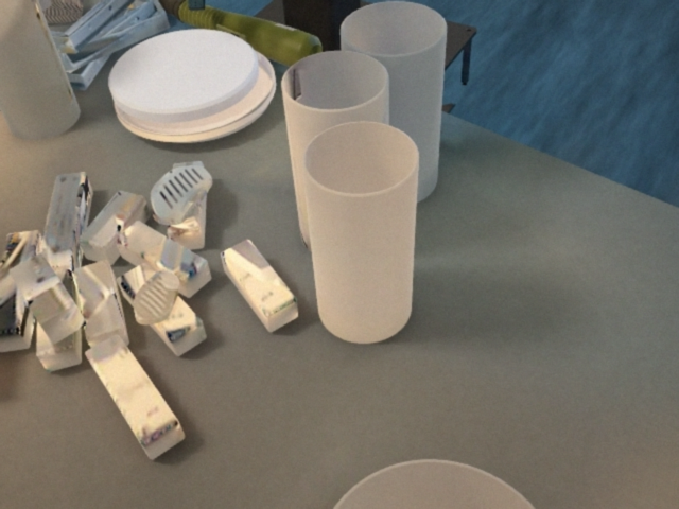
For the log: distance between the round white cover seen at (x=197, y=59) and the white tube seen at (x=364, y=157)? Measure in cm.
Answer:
The distance is about 36.7 centimeters.
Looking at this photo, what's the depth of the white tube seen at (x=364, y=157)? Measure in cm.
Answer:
56.1 centimeters or so.
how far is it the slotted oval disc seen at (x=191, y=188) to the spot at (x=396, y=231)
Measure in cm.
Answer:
Straight line: 26.2 centimeters.
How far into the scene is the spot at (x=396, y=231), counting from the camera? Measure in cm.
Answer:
Roughly 51.9 centimeters from the viewpoint.
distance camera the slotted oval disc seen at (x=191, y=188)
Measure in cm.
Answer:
The camera is 70.2 centimeters from the slotted oval disc seen at (x=191, y=188).
